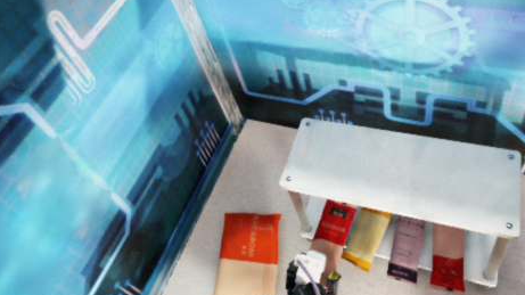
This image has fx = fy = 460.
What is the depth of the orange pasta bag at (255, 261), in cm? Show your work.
True span ~ 16.6 cm
Edges: (218, 258), (277, 264)
Apparent span = sqrt((277 - 218)**2 + (264 - 258)**2) = 59 px
Distance = focal length * true span / apparent span = 460 * 16.6 / 59 = 129.4 cm
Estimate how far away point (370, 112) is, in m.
1.371
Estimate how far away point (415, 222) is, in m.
1.197
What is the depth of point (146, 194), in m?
1.273
